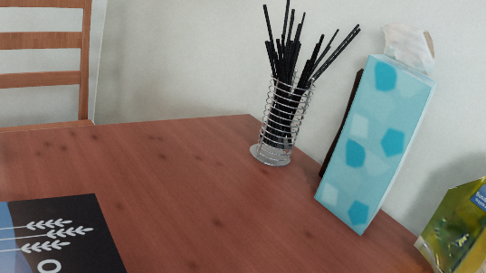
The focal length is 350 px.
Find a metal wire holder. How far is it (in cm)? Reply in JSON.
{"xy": [278, 158], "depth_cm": 67.2}
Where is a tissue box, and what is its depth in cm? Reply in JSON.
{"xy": [355, 198], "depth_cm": 50.3}
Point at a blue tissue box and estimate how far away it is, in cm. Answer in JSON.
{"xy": [400, 86], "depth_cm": 42.8}
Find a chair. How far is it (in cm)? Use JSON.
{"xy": [58, 37], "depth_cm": 117.3}
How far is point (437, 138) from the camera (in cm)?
49.2
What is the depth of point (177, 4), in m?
1.143
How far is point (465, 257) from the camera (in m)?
0.354
